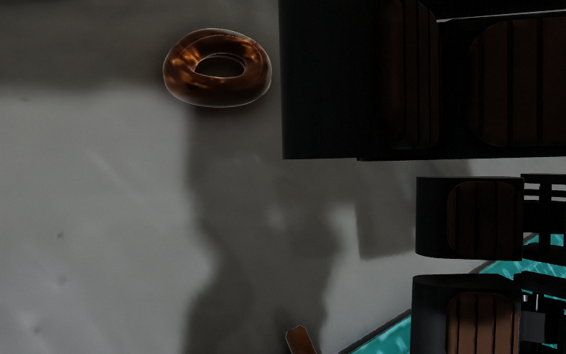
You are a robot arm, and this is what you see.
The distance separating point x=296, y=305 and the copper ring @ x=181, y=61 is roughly 0.093 m.
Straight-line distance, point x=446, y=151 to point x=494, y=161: 0.179 m.
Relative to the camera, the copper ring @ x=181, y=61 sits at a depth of 0.147 m.
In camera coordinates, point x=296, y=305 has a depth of 0.135 m.
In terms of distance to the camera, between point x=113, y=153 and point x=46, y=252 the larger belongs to point x=113, y=153.
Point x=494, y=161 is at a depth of 0.221 m.
